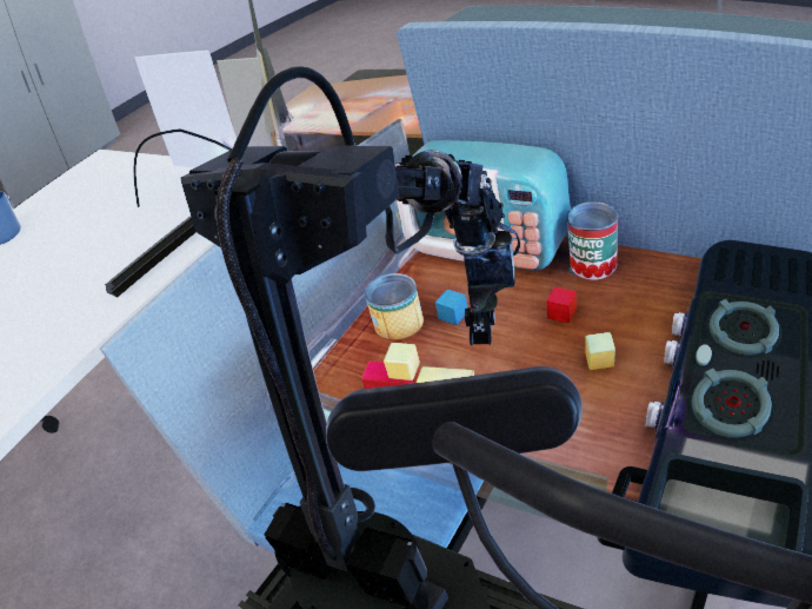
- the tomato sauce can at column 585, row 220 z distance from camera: 80 cm
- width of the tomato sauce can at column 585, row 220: 6 cm
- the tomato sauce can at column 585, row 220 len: 11 cm
